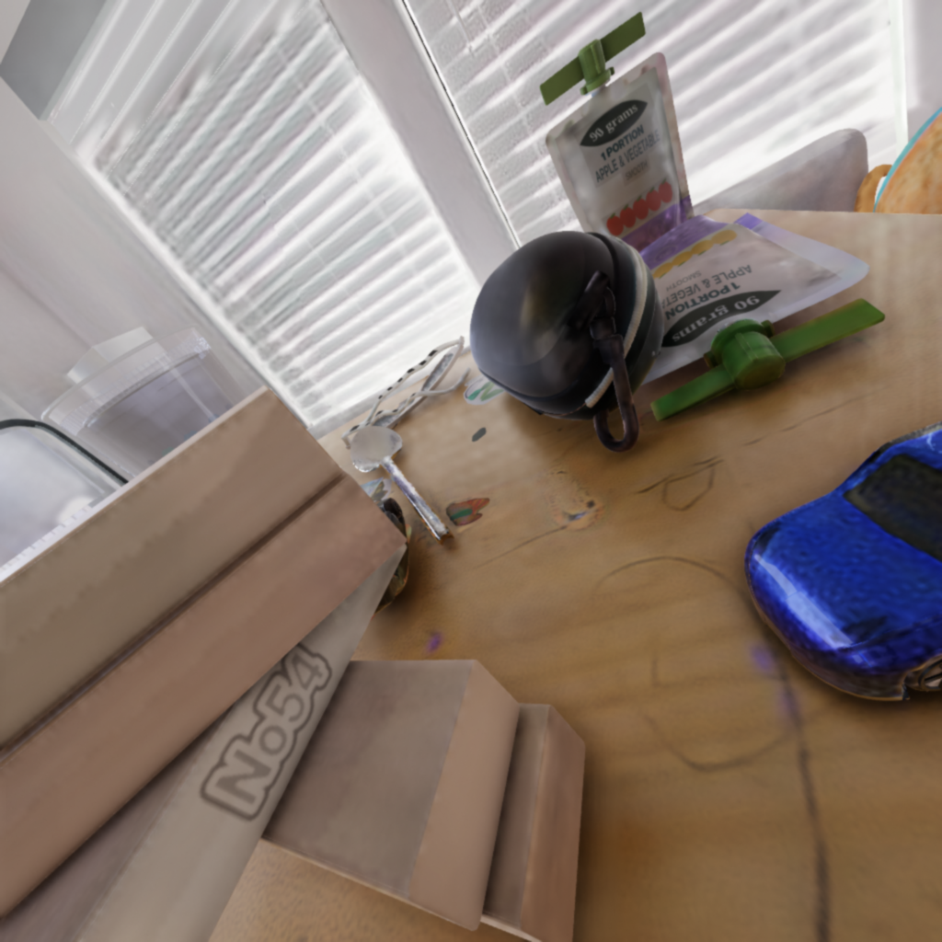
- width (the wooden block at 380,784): 3.0 centimetres.
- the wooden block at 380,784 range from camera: 5.2 centimetres.
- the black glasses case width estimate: 7.1 centimetres.
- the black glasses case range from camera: 13.2 centimetres.
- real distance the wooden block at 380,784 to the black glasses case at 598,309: 13.2 centimetres.
